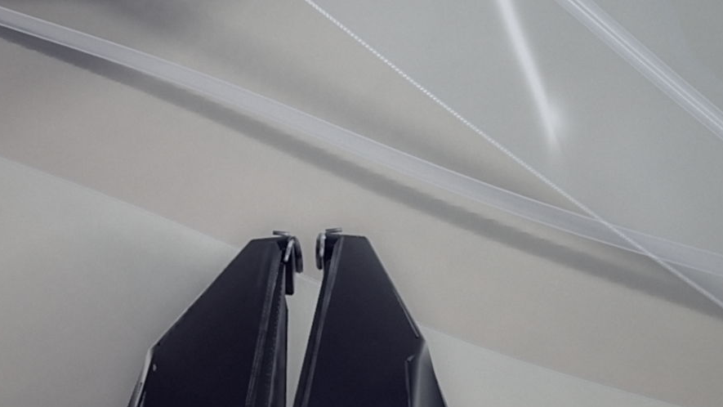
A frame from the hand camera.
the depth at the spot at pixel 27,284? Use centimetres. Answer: 12.7
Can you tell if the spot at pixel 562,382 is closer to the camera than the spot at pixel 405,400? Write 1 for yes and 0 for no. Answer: 0
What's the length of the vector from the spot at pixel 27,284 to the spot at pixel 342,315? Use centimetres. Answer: 5.4
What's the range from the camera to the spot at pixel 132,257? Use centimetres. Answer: 12.8
